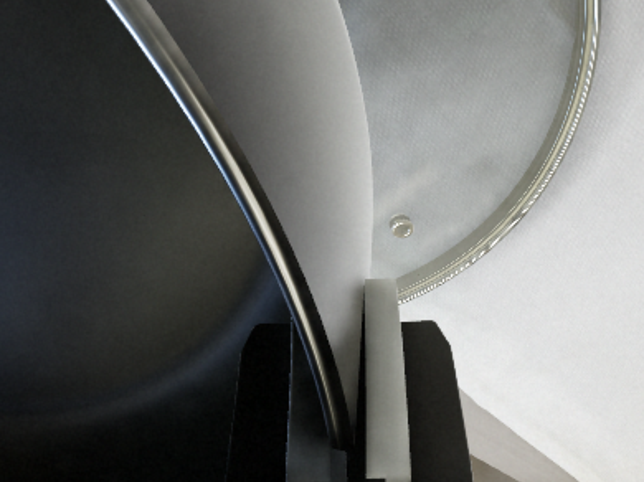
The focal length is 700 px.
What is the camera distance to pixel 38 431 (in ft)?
0.75

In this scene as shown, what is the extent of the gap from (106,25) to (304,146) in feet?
0.33

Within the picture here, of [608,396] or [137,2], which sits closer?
[137,2]

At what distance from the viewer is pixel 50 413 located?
228 millimetres

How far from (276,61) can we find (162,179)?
0.360 feet

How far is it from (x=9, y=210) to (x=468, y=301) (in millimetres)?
203

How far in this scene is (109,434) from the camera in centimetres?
22.3

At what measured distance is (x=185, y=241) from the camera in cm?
18.7

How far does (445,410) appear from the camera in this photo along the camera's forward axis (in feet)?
0.28

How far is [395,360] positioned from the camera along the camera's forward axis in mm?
86

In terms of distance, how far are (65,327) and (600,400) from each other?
0.874ft

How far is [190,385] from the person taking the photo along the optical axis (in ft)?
0.70

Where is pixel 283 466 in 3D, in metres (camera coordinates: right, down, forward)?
(-0.004, 0.025, 0.079)

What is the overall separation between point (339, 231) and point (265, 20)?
0.97 inches

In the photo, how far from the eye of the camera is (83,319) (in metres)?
0.20

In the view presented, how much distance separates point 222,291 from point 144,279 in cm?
2.1

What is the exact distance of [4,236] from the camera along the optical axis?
19.0 centimetres

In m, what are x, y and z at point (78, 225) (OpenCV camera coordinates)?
(-0.063, -0.004, 0.186)

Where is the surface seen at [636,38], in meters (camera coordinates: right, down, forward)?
(0.113, -0.072, 0.244)
